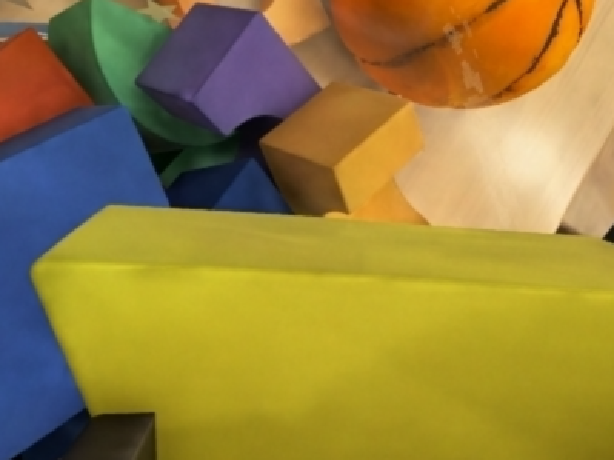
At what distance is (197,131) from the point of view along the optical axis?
24.6 centimetres

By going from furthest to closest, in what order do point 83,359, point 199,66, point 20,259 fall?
point 199,66
point 20,259
point 83,359

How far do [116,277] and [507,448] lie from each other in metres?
0.040

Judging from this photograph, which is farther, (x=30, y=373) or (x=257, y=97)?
(x=257, y=97)

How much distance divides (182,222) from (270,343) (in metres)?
0.027

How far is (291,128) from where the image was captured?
0.225 m

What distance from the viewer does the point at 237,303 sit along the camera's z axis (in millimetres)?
64

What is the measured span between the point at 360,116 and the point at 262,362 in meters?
0.161

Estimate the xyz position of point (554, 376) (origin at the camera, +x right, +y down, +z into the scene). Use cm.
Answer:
(2.4, 1.4, 6.9)

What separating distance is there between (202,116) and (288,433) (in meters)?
0.157

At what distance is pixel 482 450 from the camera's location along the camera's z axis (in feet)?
0.227

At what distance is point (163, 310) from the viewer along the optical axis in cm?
6.3

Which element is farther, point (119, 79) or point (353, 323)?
point (119, 79)

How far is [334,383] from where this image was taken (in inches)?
2.60

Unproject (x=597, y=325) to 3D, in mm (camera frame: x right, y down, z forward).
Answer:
(28, 9, 69)

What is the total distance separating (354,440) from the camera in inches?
2.65

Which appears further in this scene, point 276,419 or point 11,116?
point 11,116

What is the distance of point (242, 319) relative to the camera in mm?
64

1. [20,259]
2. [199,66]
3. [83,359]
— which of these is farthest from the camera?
[199,66]

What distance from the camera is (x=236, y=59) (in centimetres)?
20.9

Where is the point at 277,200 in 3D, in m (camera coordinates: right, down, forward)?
(-0.010, -0.010, 0.230)
